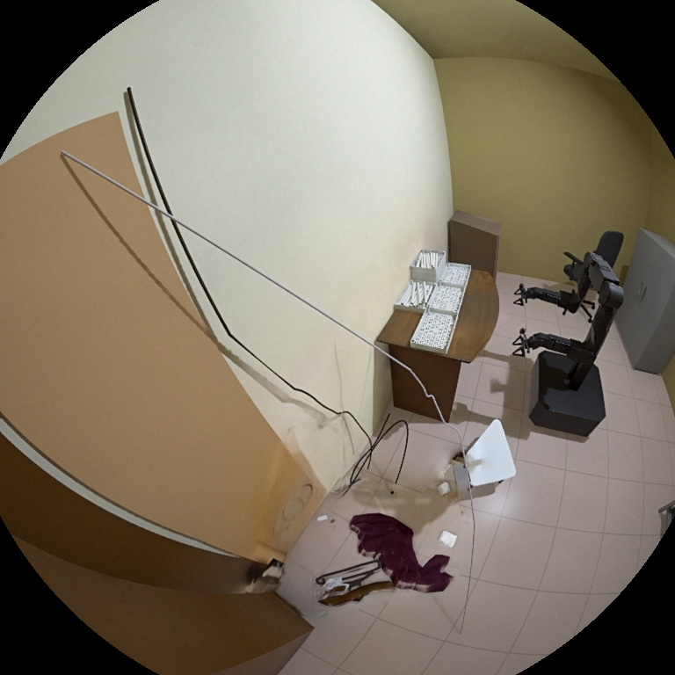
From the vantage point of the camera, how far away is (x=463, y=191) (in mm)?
2715

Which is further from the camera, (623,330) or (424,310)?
(623,330)

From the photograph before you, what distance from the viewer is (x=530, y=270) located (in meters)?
2.862

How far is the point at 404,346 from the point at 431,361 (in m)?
0.232

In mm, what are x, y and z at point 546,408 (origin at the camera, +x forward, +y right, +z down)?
(1326, 1395, 473)

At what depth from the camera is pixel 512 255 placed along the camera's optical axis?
2.890 metres

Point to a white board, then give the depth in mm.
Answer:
(489, 466), 1222 mm

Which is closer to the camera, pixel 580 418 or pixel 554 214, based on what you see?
pixel 580 418

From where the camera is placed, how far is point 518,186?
2286mm

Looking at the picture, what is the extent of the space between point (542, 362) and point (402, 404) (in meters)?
1.186

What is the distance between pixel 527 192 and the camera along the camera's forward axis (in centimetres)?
226.2

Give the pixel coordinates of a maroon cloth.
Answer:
[400,555]

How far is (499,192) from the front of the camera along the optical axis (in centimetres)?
247.0

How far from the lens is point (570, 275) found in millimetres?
1982

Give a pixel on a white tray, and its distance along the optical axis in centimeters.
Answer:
(448,316), 145.8 centimeters

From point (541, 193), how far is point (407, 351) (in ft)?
9.287

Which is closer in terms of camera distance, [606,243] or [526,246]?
[606,243]

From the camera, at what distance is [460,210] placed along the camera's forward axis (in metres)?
2.904

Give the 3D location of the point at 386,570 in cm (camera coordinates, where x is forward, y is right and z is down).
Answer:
(104.8, 27.4, 130.9)

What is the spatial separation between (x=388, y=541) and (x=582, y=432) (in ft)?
5.087
